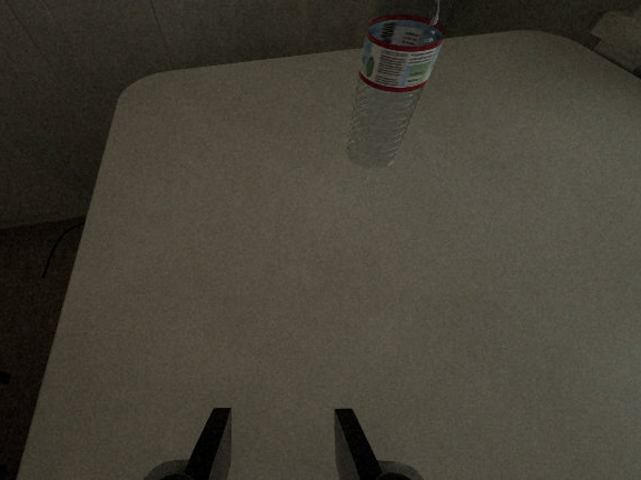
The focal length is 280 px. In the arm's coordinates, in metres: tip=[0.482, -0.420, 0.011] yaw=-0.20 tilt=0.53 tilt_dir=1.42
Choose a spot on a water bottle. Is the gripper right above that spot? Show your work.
Water bottle: at (412, 40)
Where the gripper would land: (285, 429)
Offset right in the picture ≈ 0.105 m
Offset up in the picture ≈ 0.253 m
Picture right, in the arm's axes = (cos(yaw), sin(yaw)) = (cos(-0.20), sin(-0.20)) = (0.980, -0.199)
Picture up, in the arm's axes = (-sin(yaw), cos(yaw)) = (0.199, 0.980)
Move = offset right · picture right + offset up · picture up = 0.105 · (0.980, -0.199) + 0.253 · (0.199, 0.980) = (0.153, 0.227) m
New position = tip + move = (0.482, -0.420) + (0.153, 0.227) = (0.635, -0.193) m
Distance to move = √(0.153² + 0.227²) = 0.274 m
Lined up (within 0.02 m)? 0.274 ≥ 0.02, so no
